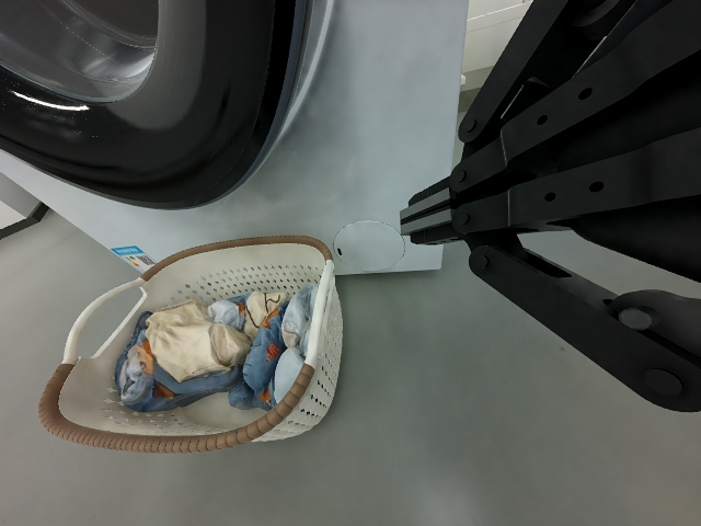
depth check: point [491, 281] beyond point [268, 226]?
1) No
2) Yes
1

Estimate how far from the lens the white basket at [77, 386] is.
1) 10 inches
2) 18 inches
1

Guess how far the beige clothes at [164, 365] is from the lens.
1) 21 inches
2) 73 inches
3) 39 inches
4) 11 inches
4

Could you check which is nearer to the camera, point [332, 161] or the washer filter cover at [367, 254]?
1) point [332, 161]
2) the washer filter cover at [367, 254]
1

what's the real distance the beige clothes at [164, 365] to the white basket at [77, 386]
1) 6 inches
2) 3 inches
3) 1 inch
2

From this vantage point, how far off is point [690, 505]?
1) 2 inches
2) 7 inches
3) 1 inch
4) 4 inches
2

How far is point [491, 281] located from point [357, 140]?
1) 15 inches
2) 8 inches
2

